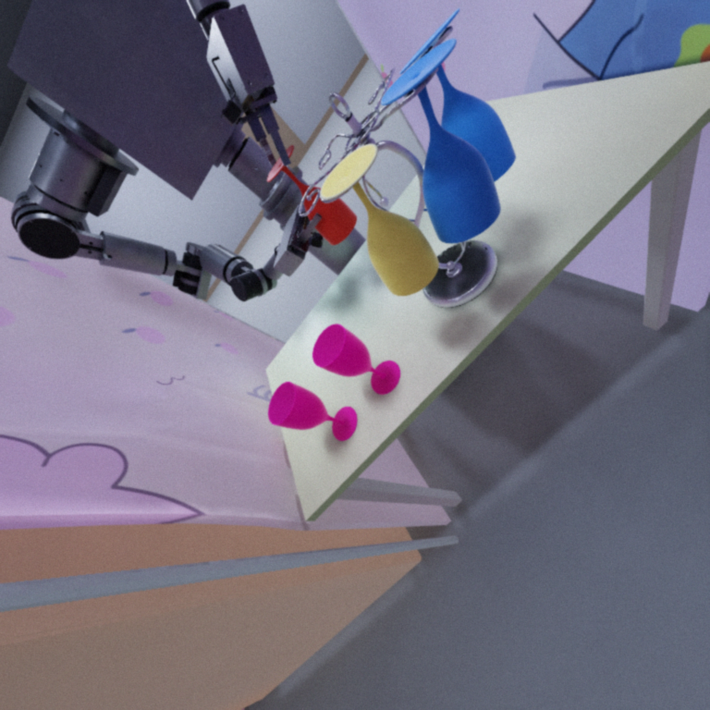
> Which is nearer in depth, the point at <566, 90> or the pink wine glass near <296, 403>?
The pink wine glass near <296, 403>.
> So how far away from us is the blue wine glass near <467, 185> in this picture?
Around 29.7 centimetres.
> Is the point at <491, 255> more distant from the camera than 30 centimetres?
Yes.
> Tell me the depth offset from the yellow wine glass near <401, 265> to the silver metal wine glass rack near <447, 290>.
Around 18.0 centimetres.
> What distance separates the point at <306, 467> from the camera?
Around 62.6 centimetres.
